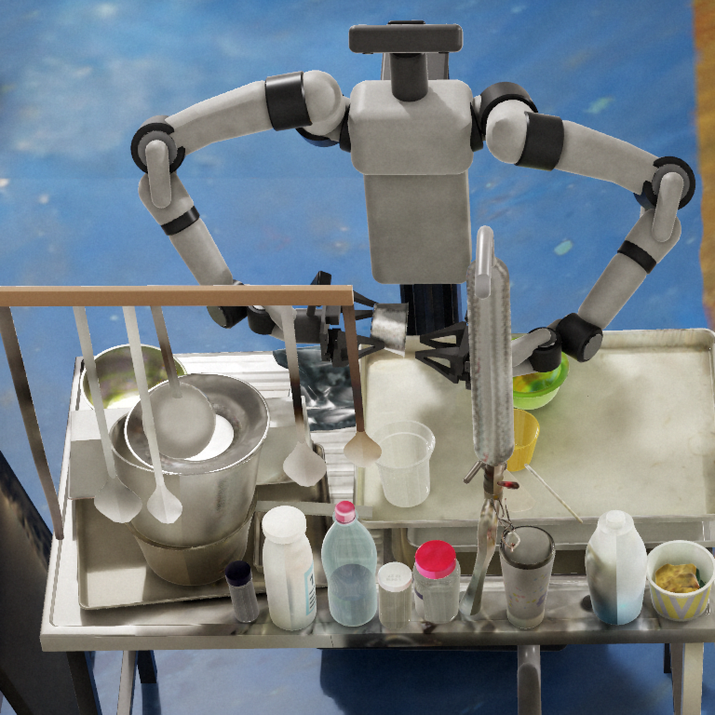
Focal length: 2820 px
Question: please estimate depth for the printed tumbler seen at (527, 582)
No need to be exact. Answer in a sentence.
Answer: It's roughly 430 centimeters from the lens.

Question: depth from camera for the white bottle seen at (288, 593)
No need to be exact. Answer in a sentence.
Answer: I'd estimate 435 centimeters.

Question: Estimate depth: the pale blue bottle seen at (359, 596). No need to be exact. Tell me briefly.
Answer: Roughly 435 centimeters.

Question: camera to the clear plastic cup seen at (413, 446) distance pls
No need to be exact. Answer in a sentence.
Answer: It's roughly 455 centimeters from the lens.

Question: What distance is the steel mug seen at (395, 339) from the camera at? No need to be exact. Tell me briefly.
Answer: Roughly 450 centimeters.

